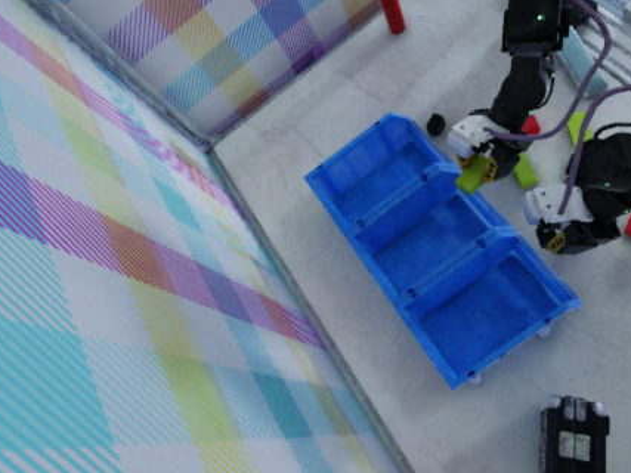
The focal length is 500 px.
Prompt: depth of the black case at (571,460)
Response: approx. 0.552 m

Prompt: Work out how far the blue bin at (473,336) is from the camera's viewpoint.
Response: approx. 0.835 m

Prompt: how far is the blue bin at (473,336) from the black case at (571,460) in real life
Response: approx. 0.295 m

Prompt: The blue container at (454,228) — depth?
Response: approx. 0.910 m

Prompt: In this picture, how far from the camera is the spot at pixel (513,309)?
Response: approx. 0.826 m

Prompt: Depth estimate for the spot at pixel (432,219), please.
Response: approx. 0.932 m

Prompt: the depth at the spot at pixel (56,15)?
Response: approx. 0.850 m

